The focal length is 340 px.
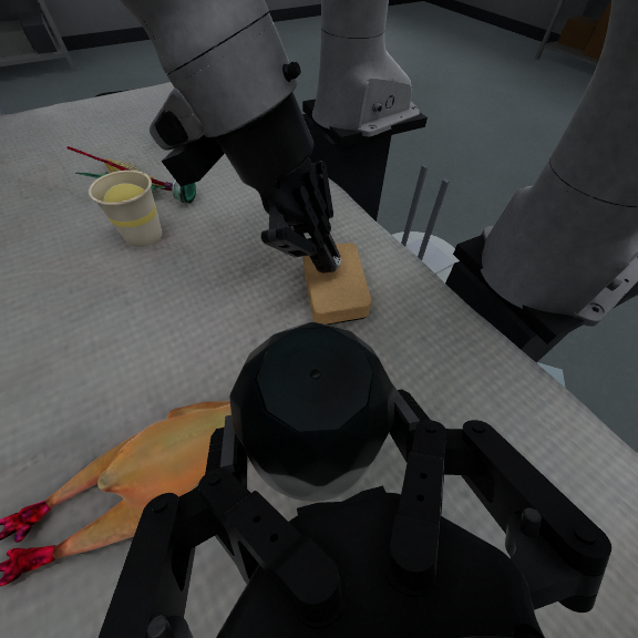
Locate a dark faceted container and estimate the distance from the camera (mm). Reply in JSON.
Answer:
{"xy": [284, 419], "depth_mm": 124}

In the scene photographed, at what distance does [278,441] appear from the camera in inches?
4.87

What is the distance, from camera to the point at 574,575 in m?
0.090

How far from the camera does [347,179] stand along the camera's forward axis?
73.6 cm

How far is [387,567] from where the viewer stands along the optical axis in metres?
0.091

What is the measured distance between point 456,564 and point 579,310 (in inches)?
15.81

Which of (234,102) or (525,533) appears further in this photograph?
(234,102)

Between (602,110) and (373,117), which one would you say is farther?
(373,117)

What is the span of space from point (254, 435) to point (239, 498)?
0.022 meters

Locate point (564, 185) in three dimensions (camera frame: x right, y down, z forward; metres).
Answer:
(0.235, -0.127, 0.317)

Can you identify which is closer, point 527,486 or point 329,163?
point 527,486

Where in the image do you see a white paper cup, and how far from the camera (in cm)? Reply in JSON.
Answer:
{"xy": [109, 181], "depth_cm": 44.8}

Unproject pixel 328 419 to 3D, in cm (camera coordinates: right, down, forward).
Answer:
(0.4, 3.7, 12.4)

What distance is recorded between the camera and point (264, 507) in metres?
0.108

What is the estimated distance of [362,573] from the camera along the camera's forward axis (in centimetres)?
9.1

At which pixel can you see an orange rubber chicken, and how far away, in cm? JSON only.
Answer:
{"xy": [182, 460], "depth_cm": 26.0}

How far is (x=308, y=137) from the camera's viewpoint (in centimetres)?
29.2

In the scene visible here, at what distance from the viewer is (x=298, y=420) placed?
12.3 centimetres

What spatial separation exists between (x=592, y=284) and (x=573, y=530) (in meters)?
0.357
